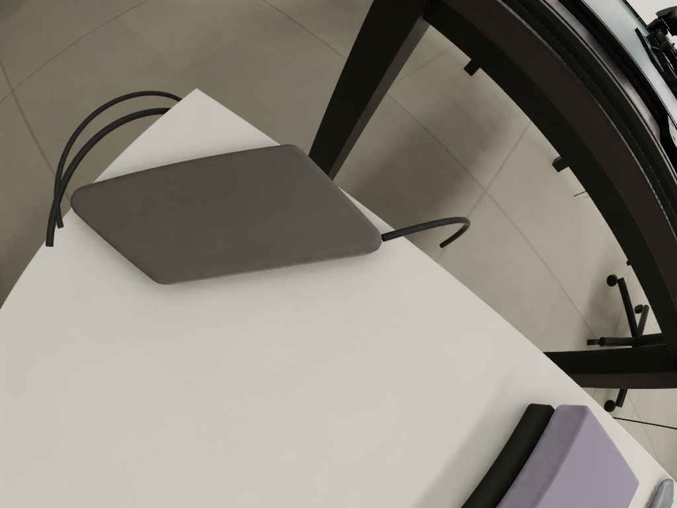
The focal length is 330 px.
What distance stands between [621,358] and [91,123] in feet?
4.517

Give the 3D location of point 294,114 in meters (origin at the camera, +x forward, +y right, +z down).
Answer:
(0.930, -0.133, -0.422)

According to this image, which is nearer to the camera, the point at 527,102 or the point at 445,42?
the point at 527,102

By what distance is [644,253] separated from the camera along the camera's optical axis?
0.786ft

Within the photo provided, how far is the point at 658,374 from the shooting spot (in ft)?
0.935

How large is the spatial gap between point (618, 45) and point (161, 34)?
4.198 ft

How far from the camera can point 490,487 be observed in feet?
0.273

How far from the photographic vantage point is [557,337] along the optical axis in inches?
40.26

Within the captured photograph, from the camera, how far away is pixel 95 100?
2.498ft

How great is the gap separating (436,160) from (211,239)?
42.02 inches

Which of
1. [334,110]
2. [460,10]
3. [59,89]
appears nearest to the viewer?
[460,10]

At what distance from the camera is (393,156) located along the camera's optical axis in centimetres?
98.8

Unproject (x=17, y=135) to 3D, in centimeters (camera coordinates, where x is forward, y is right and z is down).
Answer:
(65.6, -104.9, -38.6)

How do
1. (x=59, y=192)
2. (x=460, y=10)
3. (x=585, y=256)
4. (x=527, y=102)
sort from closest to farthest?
(x=59, y=192)
(x=460, y=10)
(x=527, y=102)
(x=585, y=256)

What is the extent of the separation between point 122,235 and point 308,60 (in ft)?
3.753

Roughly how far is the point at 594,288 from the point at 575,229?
279 millimetres

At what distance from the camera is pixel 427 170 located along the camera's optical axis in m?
1.013

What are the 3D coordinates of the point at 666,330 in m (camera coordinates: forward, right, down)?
(0.258, 0.412, 0.096)

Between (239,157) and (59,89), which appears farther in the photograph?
(59,89)

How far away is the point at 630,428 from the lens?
1.078 m

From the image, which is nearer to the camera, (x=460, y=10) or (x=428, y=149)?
(x=460, y=10)

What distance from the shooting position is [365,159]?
95.8 cm

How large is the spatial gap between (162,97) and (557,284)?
5.013 ft
